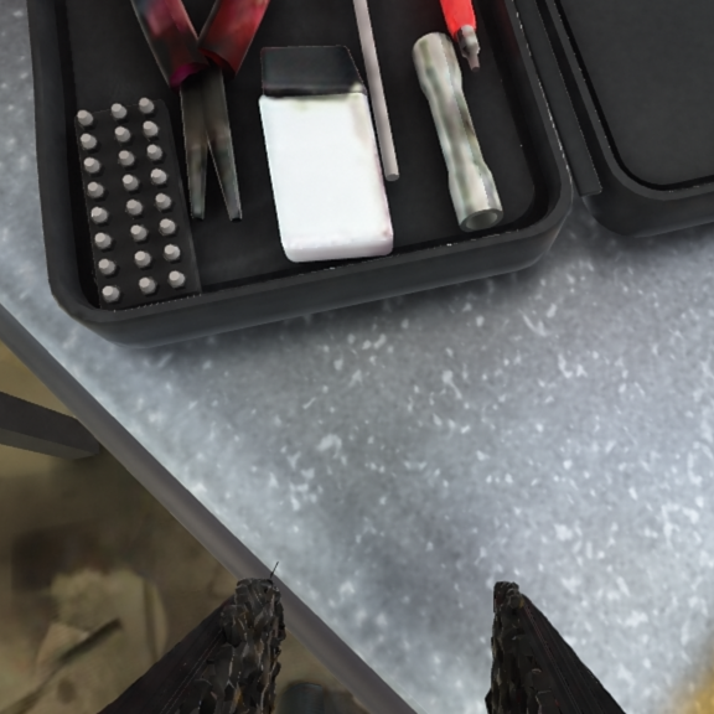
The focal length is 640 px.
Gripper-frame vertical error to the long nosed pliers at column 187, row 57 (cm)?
The gripper's vertical error to the long nosed pliers at column 187, row 57, expressed in its own frame, is 8.1cm up.

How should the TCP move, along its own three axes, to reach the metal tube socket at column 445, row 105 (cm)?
Shift 1.3cm to the right, 6.6cm up and 16.3cm forward.

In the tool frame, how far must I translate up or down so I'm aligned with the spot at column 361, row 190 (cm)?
The gripper's vertical error to the spot at column 361, row 190, expressed in its own frame, is 4.1cm up.

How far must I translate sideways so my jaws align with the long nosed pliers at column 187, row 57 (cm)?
Something like 7.5cm to the left.

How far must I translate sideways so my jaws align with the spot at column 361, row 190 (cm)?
Something like 1.4cm to the left.

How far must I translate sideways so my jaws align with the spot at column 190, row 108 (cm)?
Something like 7.4cm to the left.

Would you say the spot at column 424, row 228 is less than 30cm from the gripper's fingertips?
Yes

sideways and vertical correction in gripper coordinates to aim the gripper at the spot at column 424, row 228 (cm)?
To line the gripper up with the spot at column 424, row 228 in its own frame, it should move 0.6cm to the right and 2.7cm up.

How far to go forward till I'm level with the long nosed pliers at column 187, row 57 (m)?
Roughly 0.167m ahead of the tips.

